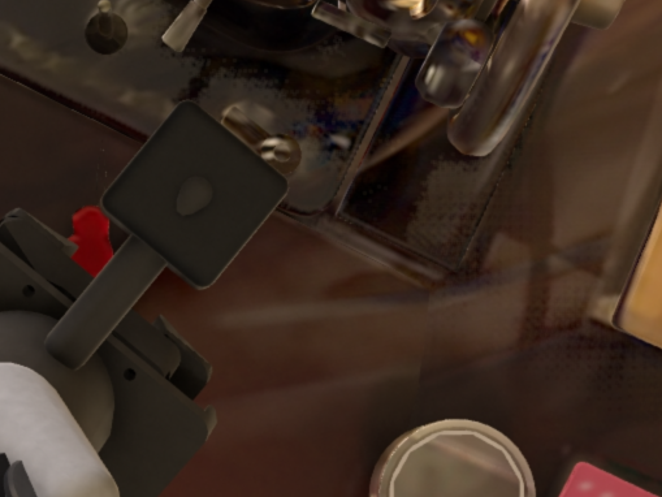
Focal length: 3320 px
Measured point to point, the surface at (x=333, y=109) and the surface at (x=360, y=20) are 7.2 inches apart.
The surface at (x=254, y=51) and the surface at (x=191, y=403) sit about 7.3 inches from each other.
The surface at (x=132, y=51) lies at a distance from the surface at (x=104, y=476) of about 10.7 inches.
The depth of the surface at (x=333, y=109) is 45.7 inches.
The estimated depth of the surface at (x=190, y=368) from the camera is 41.0 inches.
Along the camera's viewing axis, the surface at (x=132, y=51) is 45.5 inches out.
